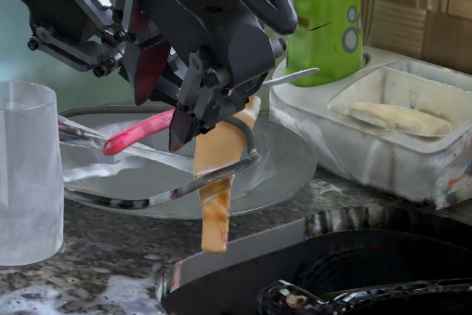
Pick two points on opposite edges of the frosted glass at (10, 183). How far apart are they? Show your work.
Actual size ≈ 12.9 cm
Edge pixels: (10, 80), (10, 265)
Apparent size = 265 - 80 = 185 px
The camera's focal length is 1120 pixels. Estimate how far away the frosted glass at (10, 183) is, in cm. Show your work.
Depth = focal length * actual size / apparent size = 1120 * 12.9 / 185 = 78.1 cm
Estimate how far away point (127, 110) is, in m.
0.965
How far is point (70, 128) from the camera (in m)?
0.901
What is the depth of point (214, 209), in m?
0.783
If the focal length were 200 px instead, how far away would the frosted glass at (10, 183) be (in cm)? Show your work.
Depth = focal length * actual size / apparent size = 200 * 12.9 / 185 = 13.9 cm
